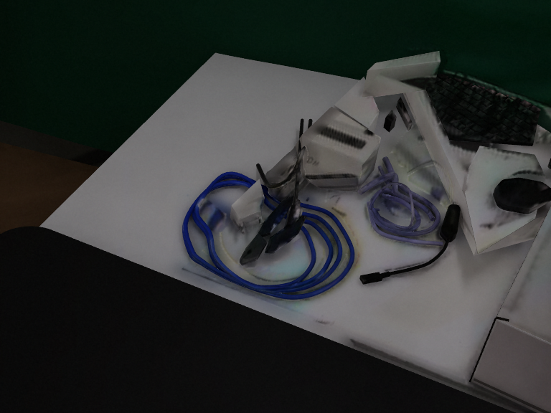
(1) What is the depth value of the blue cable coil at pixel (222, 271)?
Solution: 115cm
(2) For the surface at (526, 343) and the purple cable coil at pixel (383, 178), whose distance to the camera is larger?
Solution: the purple cable coil at pixel (383, 178)
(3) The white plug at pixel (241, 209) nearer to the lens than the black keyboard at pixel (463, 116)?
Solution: yep
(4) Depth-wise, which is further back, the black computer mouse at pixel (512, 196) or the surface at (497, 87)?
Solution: the surface at (497, 87)
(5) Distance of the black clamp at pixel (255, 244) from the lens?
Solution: 118cm
